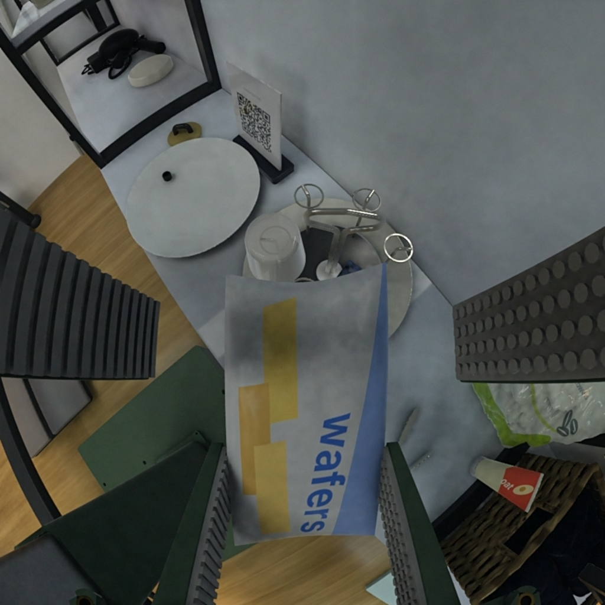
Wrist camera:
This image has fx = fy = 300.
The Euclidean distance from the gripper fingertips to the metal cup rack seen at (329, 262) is 32.8 centimeters.
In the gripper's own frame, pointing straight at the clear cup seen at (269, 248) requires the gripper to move up.
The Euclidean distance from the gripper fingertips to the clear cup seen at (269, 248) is 26.5 centimeters.
